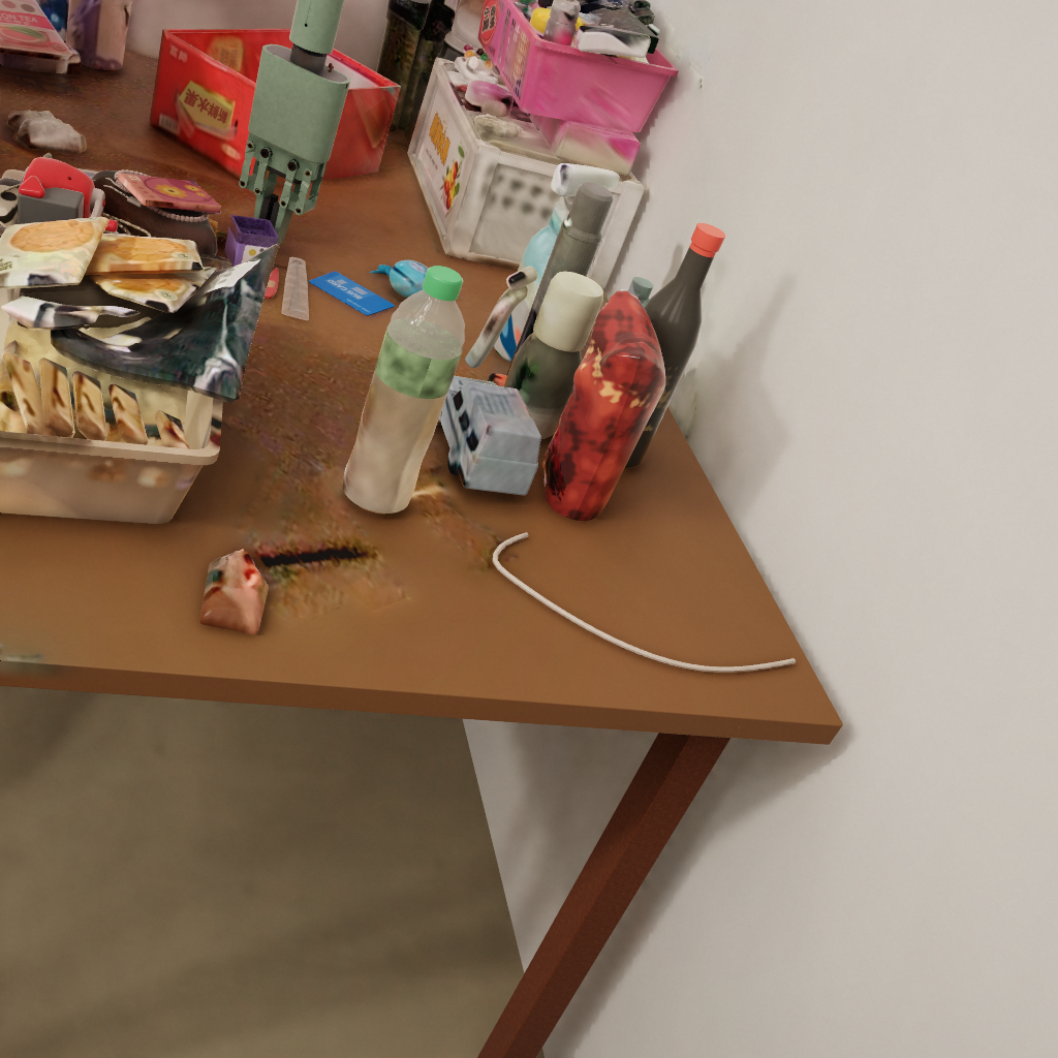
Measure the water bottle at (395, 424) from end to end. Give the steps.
True span ~ 22.6 cm
Edges: (367, 510), (448, 267)
Apparent span = sqrt((448 - 367)**2 + (510 - 267)**2) = 256 px
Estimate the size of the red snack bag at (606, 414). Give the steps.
True span ~ 20.7 cm
Edges: (568, 517), (645, 312)
Apparent span = sqrt((645 - 568)**2 + (517 - 312)**2) = 219 px
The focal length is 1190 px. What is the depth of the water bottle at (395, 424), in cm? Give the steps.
Depth = focal length * true span / apparent span = 1190 * 22.6 / 256 = 105.1 cm
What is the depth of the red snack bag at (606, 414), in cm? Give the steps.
Depth = focal length * true span / apparent span = 1190 * 20.7 / 219 = 112.5 cm
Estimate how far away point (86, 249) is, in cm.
99.9
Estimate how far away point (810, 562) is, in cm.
114.6
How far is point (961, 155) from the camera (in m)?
1.016
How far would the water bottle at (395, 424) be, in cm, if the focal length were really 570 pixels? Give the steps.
Depth = focal length * true span / apparent span = 570 * 22.6 / 256 = 50.3 cm
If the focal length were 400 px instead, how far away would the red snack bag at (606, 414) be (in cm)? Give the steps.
Depth = focal length * true span / apparent span = 400 * 20.7 / 219 = 37.8 cm
